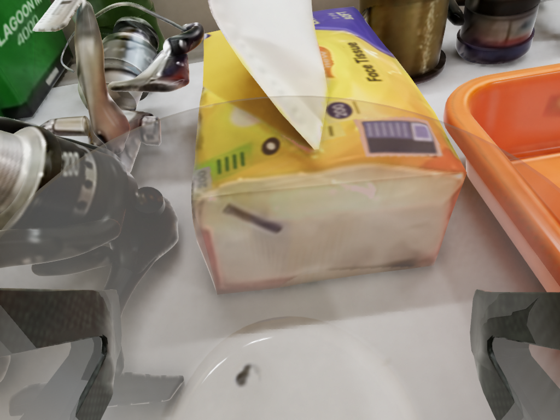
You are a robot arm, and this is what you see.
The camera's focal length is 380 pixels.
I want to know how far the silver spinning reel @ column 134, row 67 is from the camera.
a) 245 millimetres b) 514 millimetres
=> a) 245 millimetres
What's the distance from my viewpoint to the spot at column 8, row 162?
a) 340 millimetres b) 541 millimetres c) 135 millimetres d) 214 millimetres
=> c) 135 millimetres
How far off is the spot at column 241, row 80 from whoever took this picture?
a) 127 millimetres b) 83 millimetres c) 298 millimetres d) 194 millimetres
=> d) 194 millimetres
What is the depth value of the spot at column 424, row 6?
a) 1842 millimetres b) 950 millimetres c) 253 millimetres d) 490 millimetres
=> c) 253 millimetres
